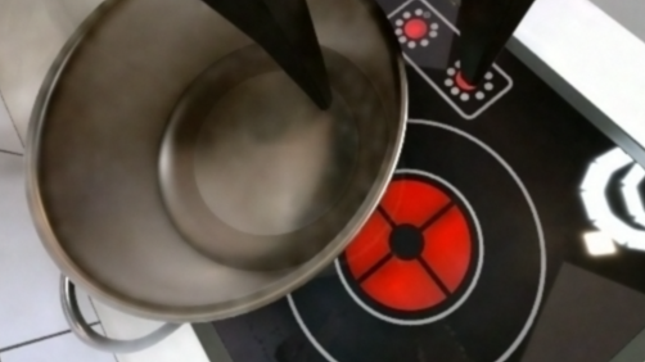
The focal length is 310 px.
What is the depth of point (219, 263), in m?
0.126
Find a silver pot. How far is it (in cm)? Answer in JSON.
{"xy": [118, 155], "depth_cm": 12.5}
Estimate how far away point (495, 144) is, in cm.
13.4
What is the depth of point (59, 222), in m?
0.092
